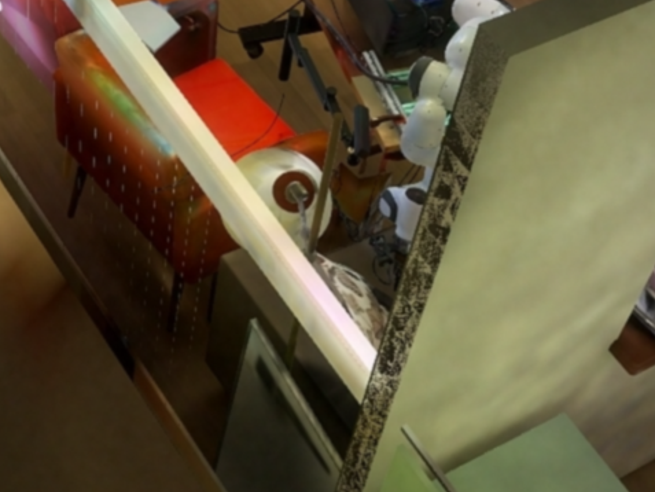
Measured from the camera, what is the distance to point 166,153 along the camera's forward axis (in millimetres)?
4468

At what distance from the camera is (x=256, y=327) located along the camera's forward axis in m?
4.25

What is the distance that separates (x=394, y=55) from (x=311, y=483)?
144.1 centimetres

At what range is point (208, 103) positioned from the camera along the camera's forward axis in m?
5.17

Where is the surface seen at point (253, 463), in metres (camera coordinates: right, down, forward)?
(-0.213, 0.627, 4.568)

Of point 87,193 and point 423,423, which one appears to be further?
point 87,193

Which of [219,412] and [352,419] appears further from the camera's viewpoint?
[219,412]

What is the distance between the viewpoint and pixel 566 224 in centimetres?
334.7

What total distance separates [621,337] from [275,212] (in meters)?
0.94

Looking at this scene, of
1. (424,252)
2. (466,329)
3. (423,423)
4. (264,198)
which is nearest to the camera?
(424,252)

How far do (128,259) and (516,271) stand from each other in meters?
2.25

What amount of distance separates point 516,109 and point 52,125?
10.257 feet

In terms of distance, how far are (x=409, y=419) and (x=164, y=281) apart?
1.83 m

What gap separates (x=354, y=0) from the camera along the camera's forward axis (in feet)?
16.62

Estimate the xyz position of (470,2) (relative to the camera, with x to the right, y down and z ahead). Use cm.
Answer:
(40.9, -69.8, 457.4)

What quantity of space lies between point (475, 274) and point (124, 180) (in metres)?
1.93

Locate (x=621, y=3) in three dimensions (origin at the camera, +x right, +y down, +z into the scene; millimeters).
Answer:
(515, -425, 2808)

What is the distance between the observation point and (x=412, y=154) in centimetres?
441.8

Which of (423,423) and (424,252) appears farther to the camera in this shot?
(423,423)

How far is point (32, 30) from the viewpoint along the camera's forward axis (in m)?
5.20

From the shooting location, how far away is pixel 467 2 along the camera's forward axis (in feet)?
15.02

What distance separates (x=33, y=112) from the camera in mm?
5693

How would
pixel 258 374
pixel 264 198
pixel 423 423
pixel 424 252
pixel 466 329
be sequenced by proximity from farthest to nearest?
pixel 258 374 > pixel 264 198 > pixel 423 423 > pixel 466 329 > pixel 424 252
